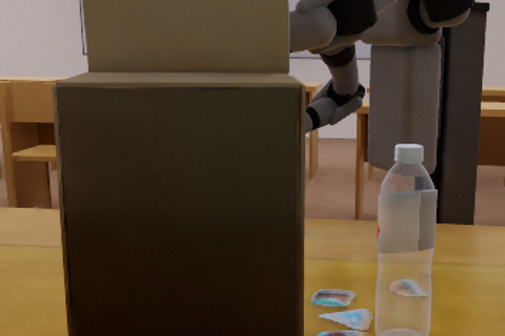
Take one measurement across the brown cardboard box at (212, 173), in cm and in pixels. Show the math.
Physical span ≈ 22.8 cm
Edges: (58, 182), (305, 169)
Span in the image = sqrt((305 - 58)^2 + (182 - 169)^2) = 247 px
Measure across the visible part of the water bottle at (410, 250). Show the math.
Physical span ≈ 6.3 cm
Edges: (376, 249), (433, 252)
Span in the image = sqrt((433 - 376)^2 + (252 - 249)^2) = 57 px
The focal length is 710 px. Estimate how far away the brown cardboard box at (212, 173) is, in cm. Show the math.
Distance from the camera = focal length * physical span / span in the image = 710 * 22.8 / 247 = 65.5 cm
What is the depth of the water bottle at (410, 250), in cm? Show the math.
Distance from the camera = focal length * physical span / span in the image = 710 * 6.3 / 57 = 78.5 cm
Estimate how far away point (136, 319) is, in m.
0.674
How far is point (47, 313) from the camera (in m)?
0.892
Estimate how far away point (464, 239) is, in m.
1.430
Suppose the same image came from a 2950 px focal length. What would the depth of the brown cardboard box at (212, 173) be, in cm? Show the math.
Distance from the camera = focal length * physical span / span in the image = 2950 * 22.8 / 247 = 272.3 cm
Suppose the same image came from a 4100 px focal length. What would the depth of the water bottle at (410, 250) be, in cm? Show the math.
Distance from the camera = focal length * physical span / span in the image = 4100 * 6.3 / 57 = 453.2 cm
